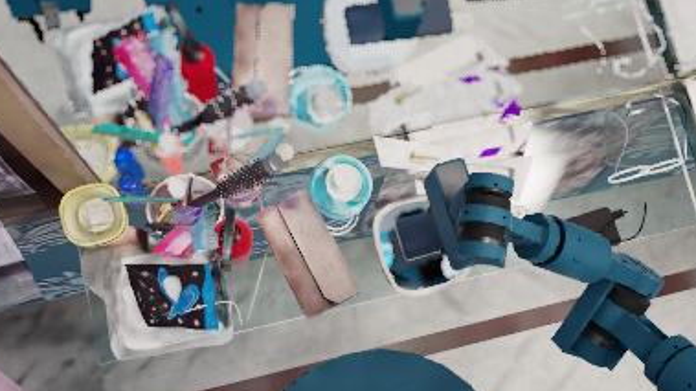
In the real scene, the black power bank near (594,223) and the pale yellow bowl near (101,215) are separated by 0.76 m, point to point.
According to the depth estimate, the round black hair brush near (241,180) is 1.21 m from the camera.
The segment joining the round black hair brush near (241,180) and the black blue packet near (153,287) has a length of 0.21 m.
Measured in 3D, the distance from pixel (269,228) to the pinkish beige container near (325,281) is 0.12 m.
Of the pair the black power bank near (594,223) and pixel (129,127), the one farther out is the black power bank near (594,223).
